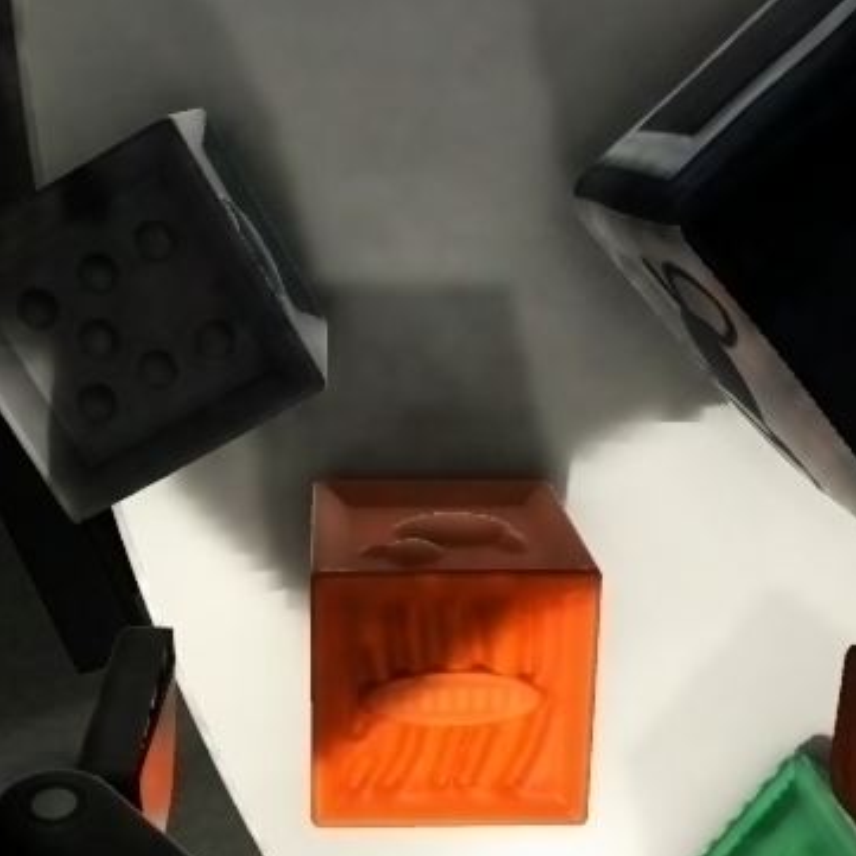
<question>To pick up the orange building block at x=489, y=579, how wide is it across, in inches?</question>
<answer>Approximately 2.1 inches.</answer>
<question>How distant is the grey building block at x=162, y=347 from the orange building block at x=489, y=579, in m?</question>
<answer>Somewhere around 0.073 meters.</answer>
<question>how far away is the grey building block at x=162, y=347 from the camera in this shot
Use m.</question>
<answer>That's 0.213 meters.</answer>
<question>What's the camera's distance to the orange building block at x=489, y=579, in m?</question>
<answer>0.219 meters.</answer>
